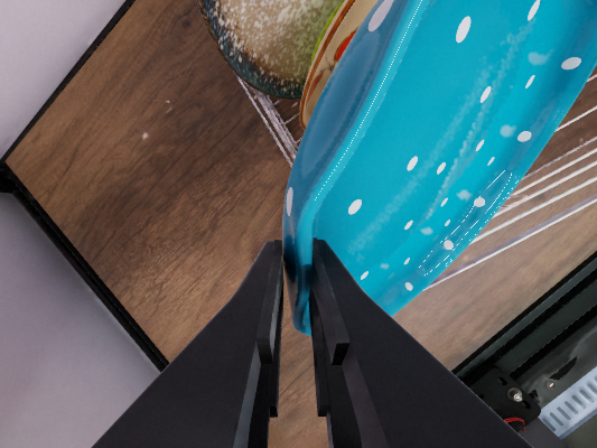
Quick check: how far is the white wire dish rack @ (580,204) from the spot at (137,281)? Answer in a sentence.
A straight line from the white wire dish rack @ (580,204) to the spot at (137,281) would be 524 mm long.

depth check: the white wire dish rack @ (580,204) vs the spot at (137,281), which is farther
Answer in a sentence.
Of the white wire dish rack @ (580,204) and the spot at (137,281), the one sitting further away is the spot at (137,281).

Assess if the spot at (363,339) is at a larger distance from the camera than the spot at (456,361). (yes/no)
No.

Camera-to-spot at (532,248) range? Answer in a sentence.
In camera coordinates, the spot at (532,248) has a depth of 331 mm.

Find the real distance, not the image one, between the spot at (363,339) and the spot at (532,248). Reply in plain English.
Straight-line distance, the spot at (363,339) to the spot at (532,248): 395 mm.

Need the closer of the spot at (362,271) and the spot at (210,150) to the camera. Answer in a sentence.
Depth-wise, of the spot at (362,271) and the spot at (210,150), the nearer is the spot at (362,271).

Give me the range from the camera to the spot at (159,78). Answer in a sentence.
The depth of the spot at (159,78) is 395 mm.

